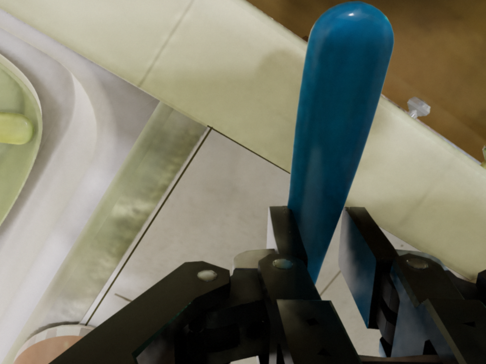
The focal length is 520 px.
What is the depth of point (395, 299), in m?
0.127
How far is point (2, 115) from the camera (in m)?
0.367
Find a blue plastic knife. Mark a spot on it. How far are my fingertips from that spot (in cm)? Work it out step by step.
Where the fingertips would meet: at (312, 235), depth ≈ 17.2 cm
Blue plastic knife: at (341, 42), depth ≈ 13.6 cm
Forward = object depth − fingertip depth = 13.6 − 17.2 = -3.6 cm
Right of the fingertips ≈ 0.0 cm
Down from the fingertips ≈ -5.4 cm
Distance = √(forward² + right² + down²) = √((-3.6)² + 0.0² + (-5.4)²) = 6.5 cm
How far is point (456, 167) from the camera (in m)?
0.267
